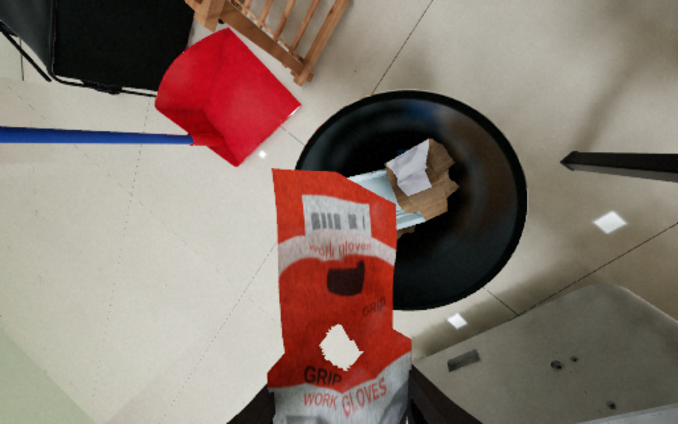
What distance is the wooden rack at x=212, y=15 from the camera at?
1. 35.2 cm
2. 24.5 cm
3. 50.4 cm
2. 24.5 cm
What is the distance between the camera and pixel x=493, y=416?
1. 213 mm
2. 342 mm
2. 342 mm
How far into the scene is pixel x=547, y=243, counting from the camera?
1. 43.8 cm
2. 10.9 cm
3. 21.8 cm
1. 43.8 cm
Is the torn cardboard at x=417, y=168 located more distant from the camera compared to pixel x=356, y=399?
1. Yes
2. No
1. Yes
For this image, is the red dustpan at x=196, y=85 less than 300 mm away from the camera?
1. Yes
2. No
2. No
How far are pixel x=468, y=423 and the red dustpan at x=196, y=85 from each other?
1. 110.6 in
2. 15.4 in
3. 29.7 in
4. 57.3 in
3. 29.7 in
